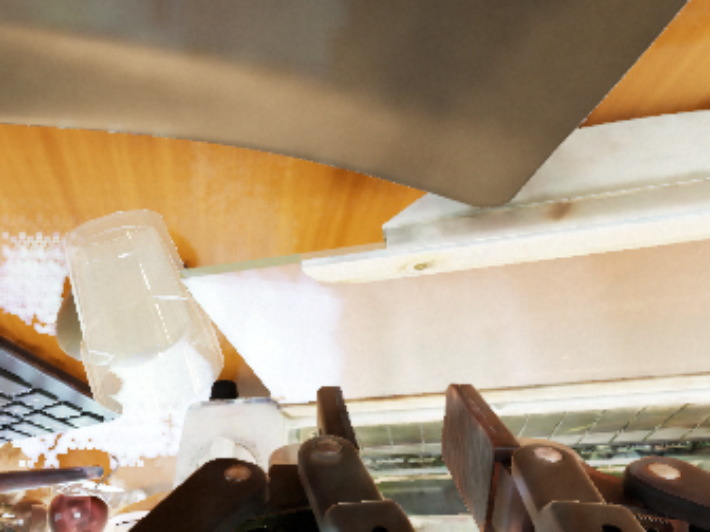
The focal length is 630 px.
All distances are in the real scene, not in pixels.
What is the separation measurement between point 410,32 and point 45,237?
15.8 centimetres

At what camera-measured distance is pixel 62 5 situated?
0.15m

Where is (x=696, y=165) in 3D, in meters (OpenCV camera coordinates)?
(0.091, -0.026, 0.198)

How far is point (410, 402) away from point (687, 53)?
0.20m

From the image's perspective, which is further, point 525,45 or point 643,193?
point 643,193

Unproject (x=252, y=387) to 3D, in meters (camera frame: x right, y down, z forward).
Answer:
(-0.068, 0.079, 0.396)

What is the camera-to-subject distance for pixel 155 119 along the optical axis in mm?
170

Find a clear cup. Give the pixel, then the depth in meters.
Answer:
(167,336), 0.206 meters

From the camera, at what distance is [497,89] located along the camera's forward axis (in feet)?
0.53

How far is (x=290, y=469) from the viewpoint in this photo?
124 millimetres

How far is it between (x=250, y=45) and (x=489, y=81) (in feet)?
0.19

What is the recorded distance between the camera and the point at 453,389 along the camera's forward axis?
16.3cm

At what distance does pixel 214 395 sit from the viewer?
1.219 ft

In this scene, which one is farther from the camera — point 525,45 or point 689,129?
point 689,129

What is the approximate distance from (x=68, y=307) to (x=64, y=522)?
510 millimetres

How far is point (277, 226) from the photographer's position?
24.1 cm

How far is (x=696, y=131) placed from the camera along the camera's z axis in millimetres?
204

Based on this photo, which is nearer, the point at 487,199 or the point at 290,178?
the point at 487,199
